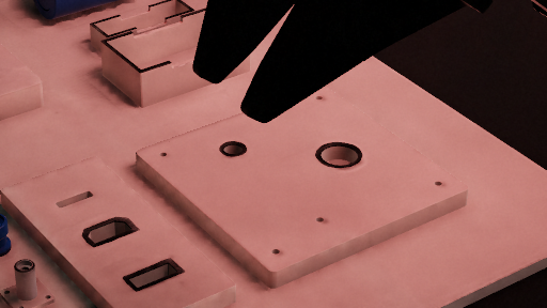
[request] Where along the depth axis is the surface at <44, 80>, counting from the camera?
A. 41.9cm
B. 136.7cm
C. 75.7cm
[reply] C. 75.7cm
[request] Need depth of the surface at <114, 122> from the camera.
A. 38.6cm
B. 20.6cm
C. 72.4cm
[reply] C. 72.4cm
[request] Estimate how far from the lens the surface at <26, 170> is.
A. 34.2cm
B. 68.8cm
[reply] B. 68.8cm
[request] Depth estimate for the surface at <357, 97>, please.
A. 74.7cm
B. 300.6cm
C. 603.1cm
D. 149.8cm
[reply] A. 74.7cm
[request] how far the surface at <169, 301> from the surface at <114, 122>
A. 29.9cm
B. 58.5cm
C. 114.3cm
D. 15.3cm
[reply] D. 15.3cm
